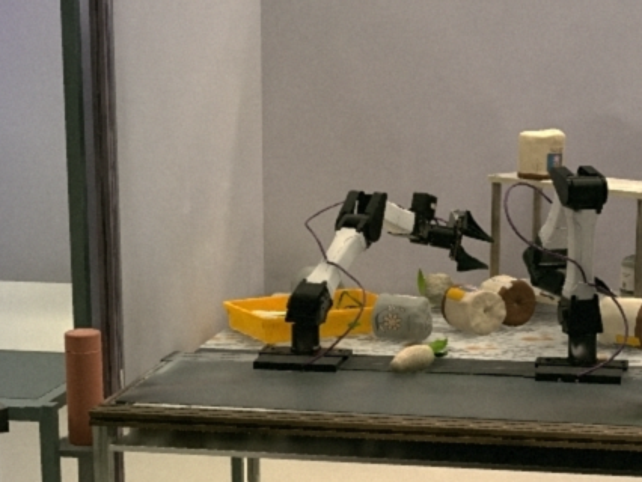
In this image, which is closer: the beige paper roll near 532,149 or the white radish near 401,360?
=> white radish
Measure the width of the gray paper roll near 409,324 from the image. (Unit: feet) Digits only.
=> 0.5
